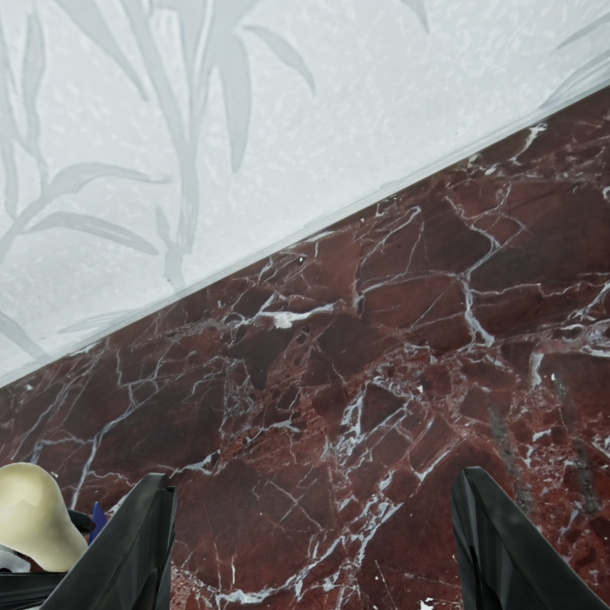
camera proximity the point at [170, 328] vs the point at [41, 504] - the point at [41, 504]
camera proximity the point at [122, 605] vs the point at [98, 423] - the point at [122, 605]
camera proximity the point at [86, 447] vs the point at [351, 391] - the point at [351, 391]
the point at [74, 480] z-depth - 541 millimetres
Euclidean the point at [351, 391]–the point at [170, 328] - 241 millimetres
